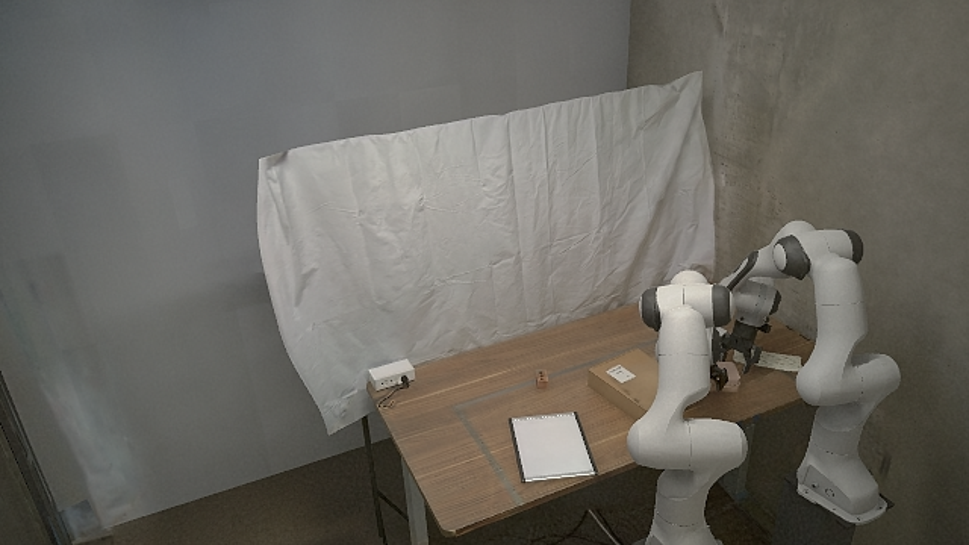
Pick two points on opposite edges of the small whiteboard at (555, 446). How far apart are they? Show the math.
Real span ≈ 21.2 cm
Endpoints: (515, 451), (587, 443)
Span in the image = √((587 − 515)² + (451 − 443)²) = 72 px
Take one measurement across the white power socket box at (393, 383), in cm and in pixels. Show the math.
Real span ≈ 13.4 cm
Endpoints: (375, 389), (414, 378)
Span in the image = √((414 − 375)² + (389 − 378)²) = 41 px
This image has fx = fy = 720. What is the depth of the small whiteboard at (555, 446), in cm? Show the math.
Depth = focal length × real span / span in the image = 720 × 21.2 / 72 = 212.0 cm
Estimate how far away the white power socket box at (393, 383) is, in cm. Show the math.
Depth = focal length × real span / span in the image = 720 × 13.4 / 41 = 235.3 cm
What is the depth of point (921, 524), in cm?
229.0
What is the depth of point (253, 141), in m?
2.672
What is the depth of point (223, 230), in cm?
275.8
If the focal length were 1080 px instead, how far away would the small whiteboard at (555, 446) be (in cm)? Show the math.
Depth = focal length × real span / span in the image = 1080 × 21.2 / 72 = 318.0 cm
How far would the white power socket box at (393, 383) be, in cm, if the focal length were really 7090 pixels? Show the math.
Depth = focal length × real span / span in the image = 7090 × 13.4 / 41 = 2317.2 cm
